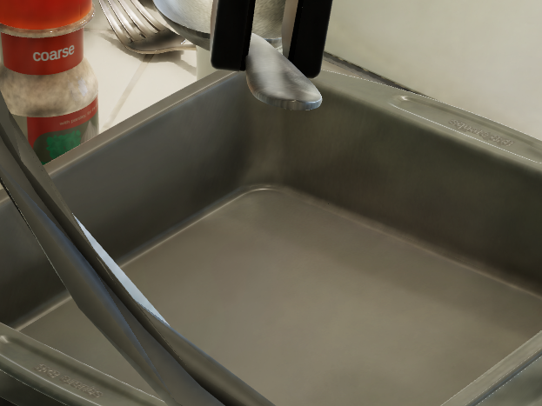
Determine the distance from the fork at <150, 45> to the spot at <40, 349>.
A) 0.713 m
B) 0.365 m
B) 0.365 m
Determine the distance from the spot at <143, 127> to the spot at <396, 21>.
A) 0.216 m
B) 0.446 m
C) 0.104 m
A) 0.216 m
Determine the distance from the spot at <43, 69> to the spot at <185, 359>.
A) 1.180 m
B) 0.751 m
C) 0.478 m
B) 0.751 m
